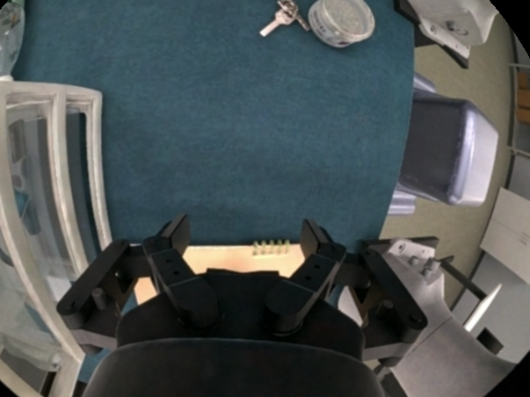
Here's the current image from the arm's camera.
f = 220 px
Question: Based on the hand-eye camera, up or down to aim at the round clear container @ <327, 34>?
Answer: Up

Question: What forward distance along the gripper's axis separates the fingertips from the silver keychain @ <279, 15> (centimetres)?
Answer: About 6.9cm

Question: Tell me the horizontal and vertical moves to align the end effector with the silver keychain @ <279, 15>. Use centimetres.
Answer: Right 3.2cm, then up 19.1cm

